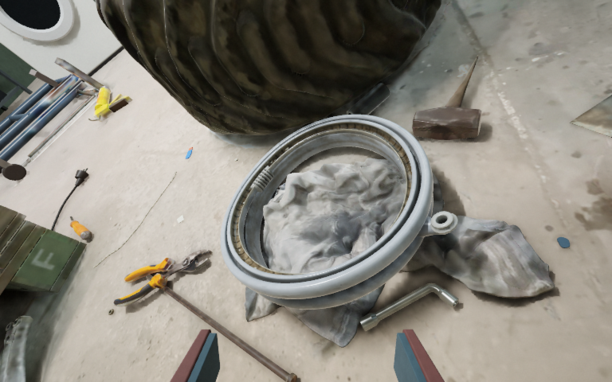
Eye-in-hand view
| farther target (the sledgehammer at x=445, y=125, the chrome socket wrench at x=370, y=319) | The sledgehammer. |
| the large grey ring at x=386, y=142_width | 299 mm. |
